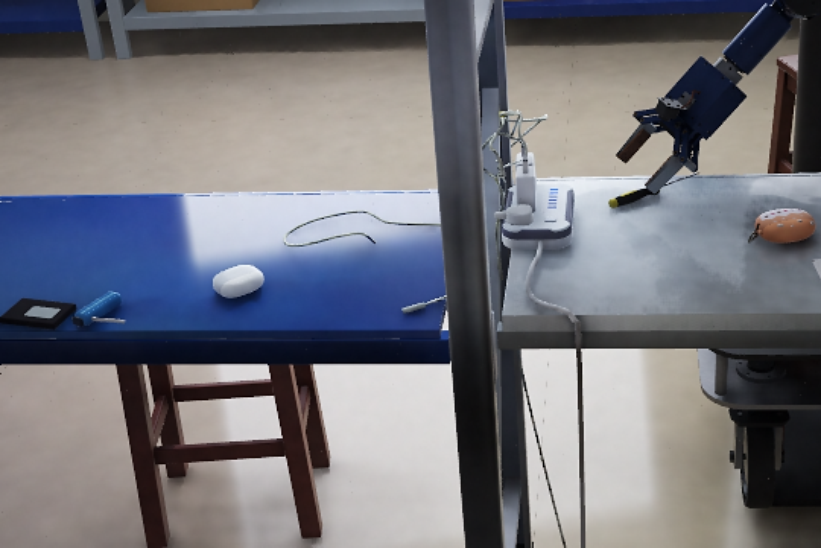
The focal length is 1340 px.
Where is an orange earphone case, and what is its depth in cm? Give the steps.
Location: (777, 230)
Edge pixels: (756, 226), (816, 226)
Size in the image = 816 - 756 = 60 px
Real size ≈ 7.8 cm
Distance from the camera = focal length · real size / size in the image = 1340 · 7.8 / 60 = 174.2 cm
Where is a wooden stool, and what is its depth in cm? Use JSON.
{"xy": [301, 379], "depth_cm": 247.1}
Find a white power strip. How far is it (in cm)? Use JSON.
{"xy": [548, 226], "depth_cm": 178.8}
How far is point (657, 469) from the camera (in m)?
2.52
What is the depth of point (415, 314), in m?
1.69
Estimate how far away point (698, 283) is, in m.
1.69
